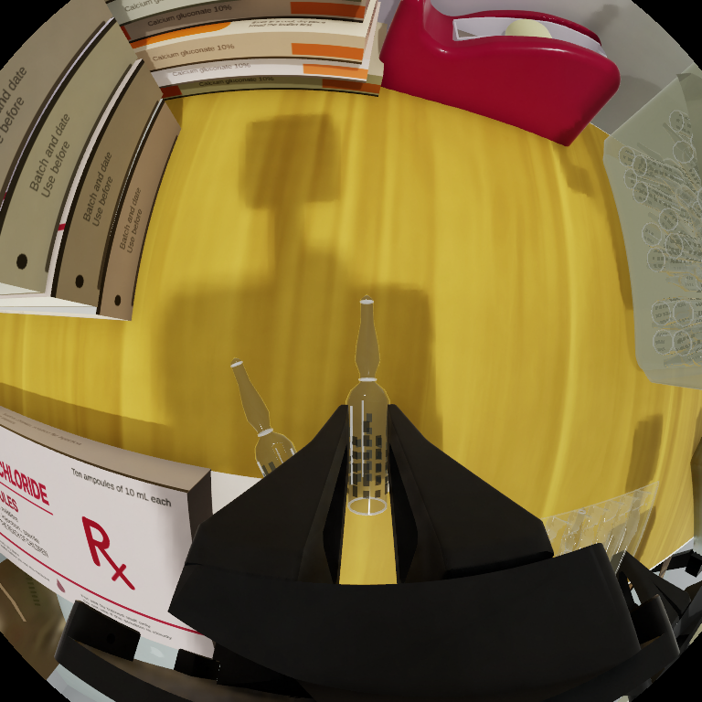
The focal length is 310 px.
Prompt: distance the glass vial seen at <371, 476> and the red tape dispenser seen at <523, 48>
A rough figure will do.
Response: 0.21 m

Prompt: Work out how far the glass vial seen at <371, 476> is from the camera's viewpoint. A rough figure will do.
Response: 0.11 m

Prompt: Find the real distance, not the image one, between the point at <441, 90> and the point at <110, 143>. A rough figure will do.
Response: 0.16 m

